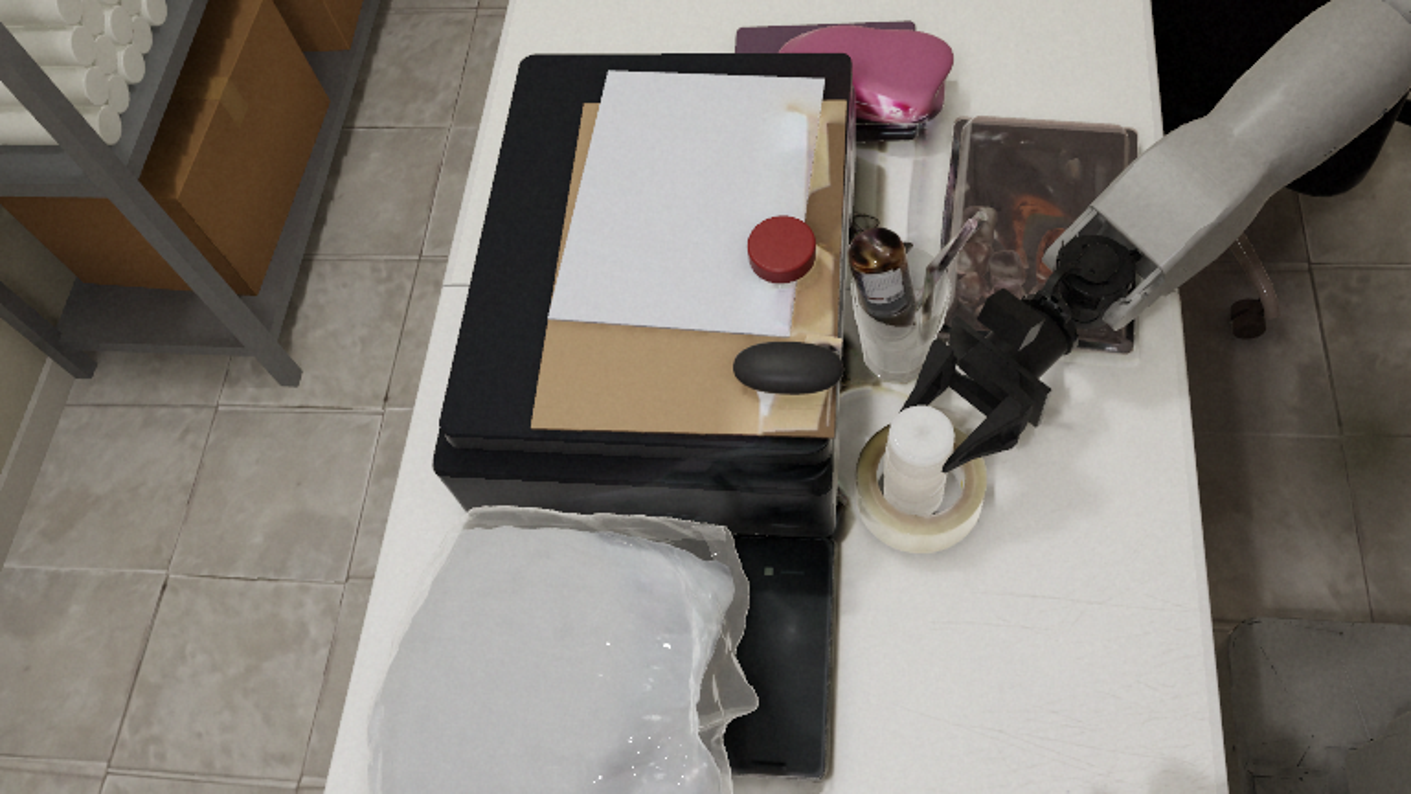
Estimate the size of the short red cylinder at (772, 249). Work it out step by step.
Real size ≈ 5.7 cm
Endpoints: (748, 249), (815, 249)
Size in pixels = 815 − 748 = 67 px
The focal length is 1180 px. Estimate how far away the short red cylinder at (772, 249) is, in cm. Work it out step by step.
Distance = focal length × real size ÷ size in pixels = 1180 × 5.7 ÷ 67 = 100.4 cm
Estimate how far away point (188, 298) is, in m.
2.066
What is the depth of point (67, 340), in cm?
205.3
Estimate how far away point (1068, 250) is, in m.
1.020
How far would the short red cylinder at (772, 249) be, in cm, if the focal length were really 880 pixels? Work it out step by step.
Distance = focal length × real size ÷ size in pixels = 880 × 5.7 ÷ 67 = 74.9 cm
